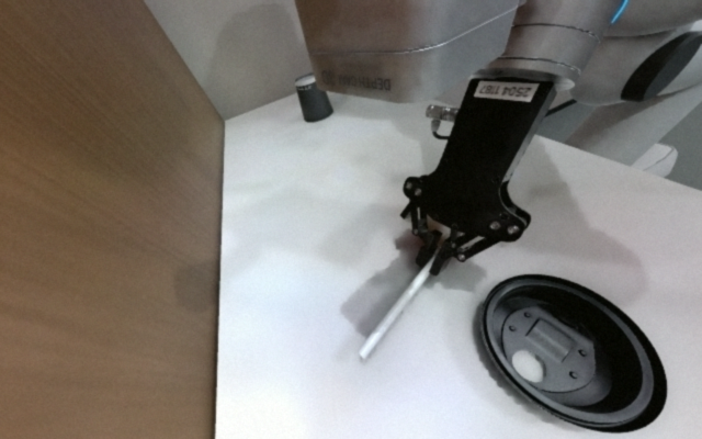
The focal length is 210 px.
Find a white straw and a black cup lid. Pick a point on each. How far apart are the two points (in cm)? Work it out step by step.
White straw: pixel (400, 304), depth ~ 17.5 cm
Black cup lid: pixel (612, 357), depth ~ 14.1 cm
Offset in the image plane ~ 13.8 cm
Depth offset = 17.5 - 14.1 = 3.4 cm
Total distance = sqrt(offset in the image plane**2 + depth offset**2) = sqrt(13.8**2 + 3.4**2) = 14.2 cm
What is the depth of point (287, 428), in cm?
15.8
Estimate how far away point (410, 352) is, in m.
0.172
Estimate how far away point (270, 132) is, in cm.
56.4
